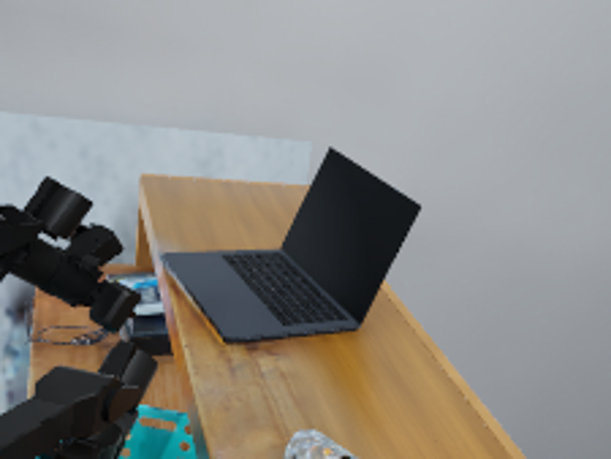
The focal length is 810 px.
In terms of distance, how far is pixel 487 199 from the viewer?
89.06 inches

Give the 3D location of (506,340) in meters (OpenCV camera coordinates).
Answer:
(0.628, 0.346, 2.456)

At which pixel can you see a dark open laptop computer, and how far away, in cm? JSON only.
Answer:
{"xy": [357, 237], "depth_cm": 135.2}

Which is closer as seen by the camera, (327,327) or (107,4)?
(327,327)

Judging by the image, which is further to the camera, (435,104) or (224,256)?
(435,104)

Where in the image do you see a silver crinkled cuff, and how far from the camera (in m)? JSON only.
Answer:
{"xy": [305, 457], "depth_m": 0.888}

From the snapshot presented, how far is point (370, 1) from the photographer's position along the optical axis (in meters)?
1.996

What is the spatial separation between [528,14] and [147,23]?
936 millimetres

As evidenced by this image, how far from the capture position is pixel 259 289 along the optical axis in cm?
136.2

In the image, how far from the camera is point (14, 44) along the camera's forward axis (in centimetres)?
187.4

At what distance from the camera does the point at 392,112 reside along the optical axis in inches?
82.98

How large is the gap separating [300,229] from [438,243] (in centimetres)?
85.8

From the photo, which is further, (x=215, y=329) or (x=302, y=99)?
(x=302, y=99)

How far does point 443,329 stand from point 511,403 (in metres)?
0.405

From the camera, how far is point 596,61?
218.6 centimetres

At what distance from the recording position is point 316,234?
1.458 meters

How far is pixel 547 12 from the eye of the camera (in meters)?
2.103

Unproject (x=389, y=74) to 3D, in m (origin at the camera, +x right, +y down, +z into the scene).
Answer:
(0.222, -0.389, 2.070)

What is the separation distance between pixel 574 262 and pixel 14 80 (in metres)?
1.562
